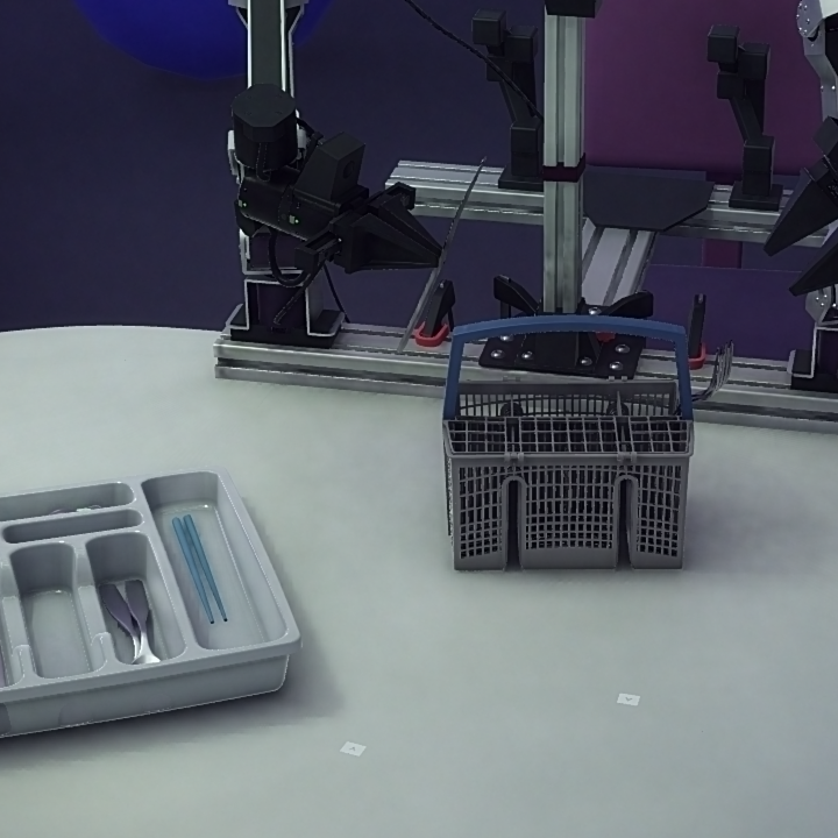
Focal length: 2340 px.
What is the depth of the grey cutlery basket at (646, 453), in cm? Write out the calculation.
Real size: about 23.1 cm
Edge pixels: (567, 315), (569, 568)
Size in the image = sqrt((569 - 567)^2 + (568 - 315)^2) = 253 px
Depth = focal length * real size / size in the image = 2340 * 23.1 / 253 = 213.7 cm
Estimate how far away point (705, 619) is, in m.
2.046
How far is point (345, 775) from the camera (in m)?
1.835
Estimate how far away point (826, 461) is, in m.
2.308
